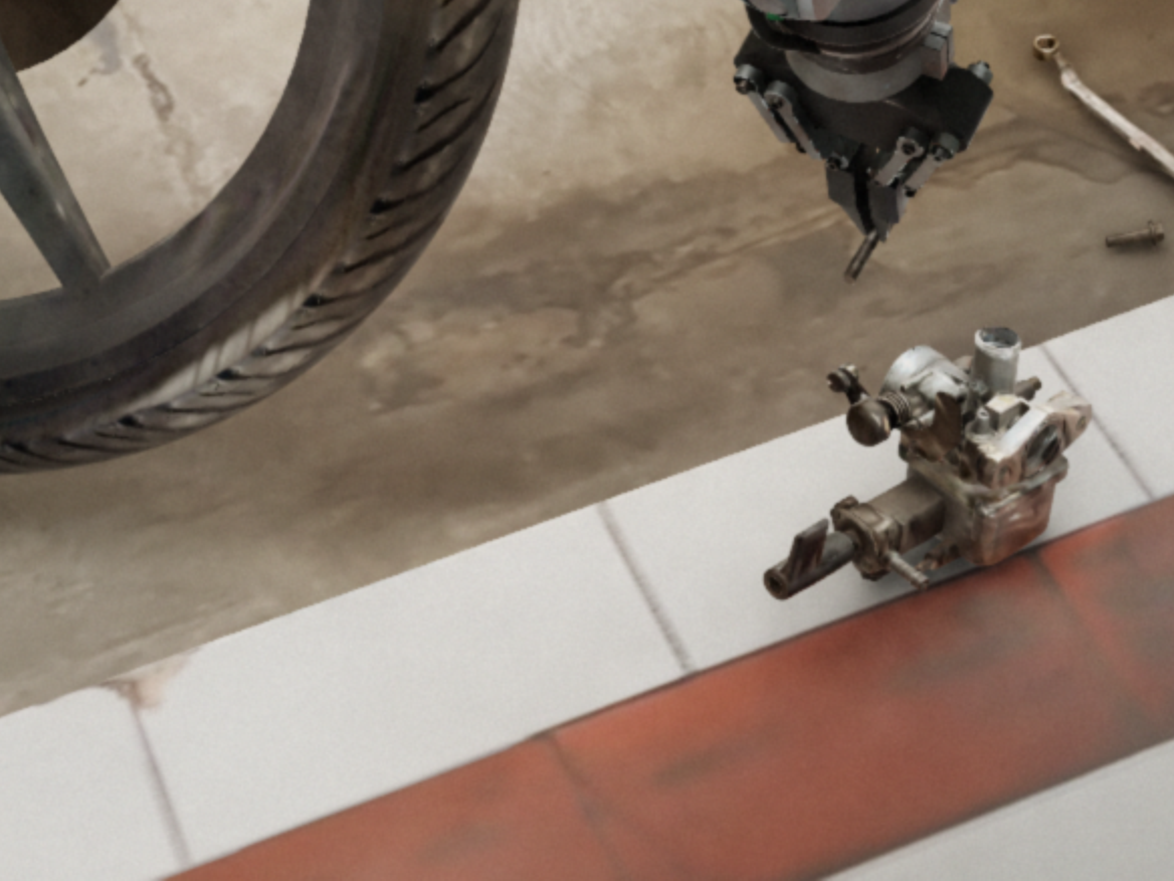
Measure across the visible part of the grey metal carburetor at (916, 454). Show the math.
Real size ~ 8.3 cm
Edge pixels: (893, 364), (945, 564)
Size in the image = sqrt((945 - 893)**2 + (564 - 364)**2) = 207 px
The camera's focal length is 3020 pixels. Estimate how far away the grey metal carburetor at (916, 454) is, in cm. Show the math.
Depth = focal length * real size / size in the image = 3020 * 8.3 / 207 = 121.1 cm
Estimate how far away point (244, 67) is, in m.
1.52
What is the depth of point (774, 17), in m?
0.96
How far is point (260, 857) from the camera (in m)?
1.14
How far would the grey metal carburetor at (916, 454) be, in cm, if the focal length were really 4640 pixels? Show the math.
Depth = focal length * real size / size in the image = 4640 * 8.3 / 207 = 186.0 cm
